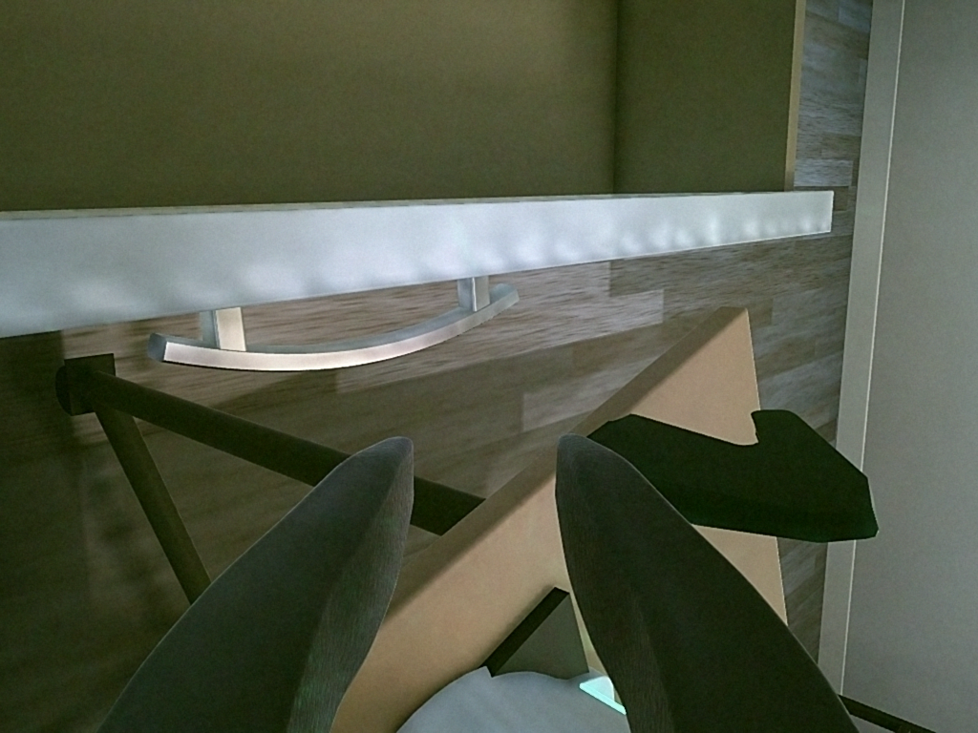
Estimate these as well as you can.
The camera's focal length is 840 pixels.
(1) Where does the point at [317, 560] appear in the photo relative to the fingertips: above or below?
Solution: below
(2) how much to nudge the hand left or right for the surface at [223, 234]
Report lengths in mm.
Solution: left: 49 mm
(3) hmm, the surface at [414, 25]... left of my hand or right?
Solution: left
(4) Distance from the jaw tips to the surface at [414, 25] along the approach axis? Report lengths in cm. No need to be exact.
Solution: 21 cm
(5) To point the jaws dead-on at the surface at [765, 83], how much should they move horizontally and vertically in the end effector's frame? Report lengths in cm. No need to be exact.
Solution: right: 13 cm, then up: 6 cm
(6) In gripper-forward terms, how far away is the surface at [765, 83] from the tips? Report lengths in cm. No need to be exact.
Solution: 26 cm
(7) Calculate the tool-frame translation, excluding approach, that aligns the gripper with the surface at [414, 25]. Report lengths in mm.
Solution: left: 28 mm, then up: 85 mm
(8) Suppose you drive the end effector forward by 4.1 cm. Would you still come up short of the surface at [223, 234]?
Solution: nope
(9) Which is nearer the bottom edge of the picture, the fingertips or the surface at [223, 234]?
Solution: the fingertips
